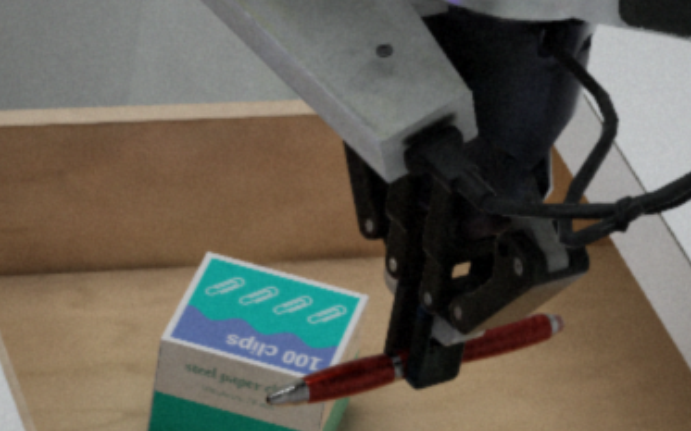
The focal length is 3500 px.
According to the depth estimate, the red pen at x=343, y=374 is 1.3 m from the camera.
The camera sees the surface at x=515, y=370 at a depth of 1.6 m.
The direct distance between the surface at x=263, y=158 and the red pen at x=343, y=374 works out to 0.3 m.
